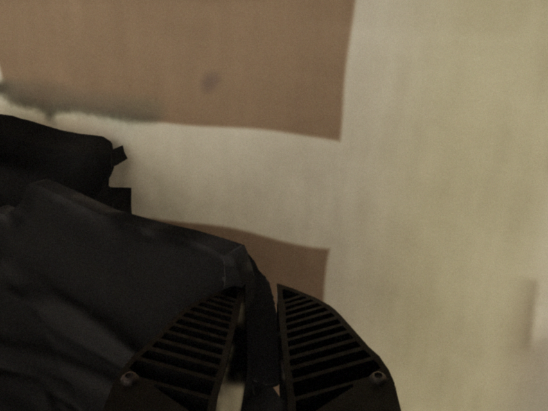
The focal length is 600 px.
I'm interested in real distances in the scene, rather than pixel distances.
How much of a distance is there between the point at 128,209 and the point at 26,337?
0.071 metres

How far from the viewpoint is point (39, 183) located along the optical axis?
193mm

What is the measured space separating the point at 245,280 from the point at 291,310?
1.9 centimetres

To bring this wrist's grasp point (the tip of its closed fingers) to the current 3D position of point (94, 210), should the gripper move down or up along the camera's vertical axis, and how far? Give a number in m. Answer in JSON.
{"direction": "up", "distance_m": 0.033}

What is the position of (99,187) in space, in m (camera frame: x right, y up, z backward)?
(-0.069, 0.007, -0.239)

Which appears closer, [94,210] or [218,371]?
[218,371]

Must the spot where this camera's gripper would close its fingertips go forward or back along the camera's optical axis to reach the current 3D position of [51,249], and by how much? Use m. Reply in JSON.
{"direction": "forward", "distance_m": 0.023}

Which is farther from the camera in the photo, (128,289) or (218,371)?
(128,289)

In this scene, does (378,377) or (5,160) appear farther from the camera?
(5,160)

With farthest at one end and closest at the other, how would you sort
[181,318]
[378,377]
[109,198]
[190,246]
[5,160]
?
[109,198] > [5,160] > [190,246] > [181,318] > [378,377]

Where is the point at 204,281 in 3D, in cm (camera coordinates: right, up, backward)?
(-2.0, -2.2, -17.5)

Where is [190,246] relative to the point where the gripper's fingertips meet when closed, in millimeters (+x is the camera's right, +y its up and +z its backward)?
(-20, 23, 0)

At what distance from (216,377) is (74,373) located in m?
0.115

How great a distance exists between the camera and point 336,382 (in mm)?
135

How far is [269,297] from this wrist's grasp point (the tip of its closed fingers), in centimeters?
0.9

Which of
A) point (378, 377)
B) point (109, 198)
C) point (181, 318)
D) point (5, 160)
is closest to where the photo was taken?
point (378, 377)

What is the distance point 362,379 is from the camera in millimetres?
130

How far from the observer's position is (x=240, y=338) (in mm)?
157

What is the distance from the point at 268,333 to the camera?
170mm

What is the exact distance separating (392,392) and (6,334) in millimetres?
160

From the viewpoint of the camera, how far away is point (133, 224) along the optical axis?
0.178 metres

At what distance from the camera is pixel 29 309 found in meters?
0.213

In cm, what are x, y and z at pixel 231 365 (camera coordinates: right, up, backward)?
(-1.0, -3.7, -14.2)

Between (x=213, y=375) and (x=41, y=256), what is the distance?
0.092m

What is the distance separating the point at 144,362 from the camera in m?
0.137

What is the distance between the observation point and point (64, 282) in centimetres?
19.7

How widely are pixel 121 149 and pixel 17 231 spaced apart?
0.220ft
